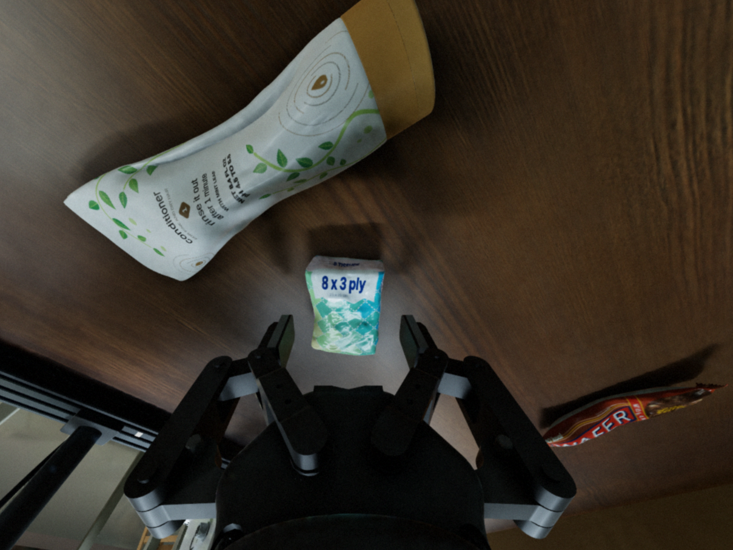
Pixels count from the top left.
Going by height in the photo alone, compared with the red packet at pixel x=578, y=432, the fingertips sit higher.
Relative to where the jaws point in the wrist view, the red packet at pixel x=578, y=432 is 6.5 inches down.
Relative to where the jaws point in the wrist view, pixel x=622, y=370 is 3.5 inches down.
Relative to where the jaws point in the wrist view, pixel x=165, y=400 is 5.4 inches down.
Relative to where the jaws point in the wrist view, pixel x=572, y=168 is 4.0 inches up.
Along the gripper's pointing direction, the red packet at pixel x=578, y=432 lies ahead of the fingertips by 1.2 inches.
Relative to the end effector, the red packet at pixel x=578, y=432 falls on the right.
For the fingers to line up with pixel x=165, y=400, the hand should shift 8.2 inches to the left.
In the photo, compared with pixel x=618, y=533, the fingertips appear higher.
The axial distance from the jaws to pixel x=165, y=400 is 1.9 inches.
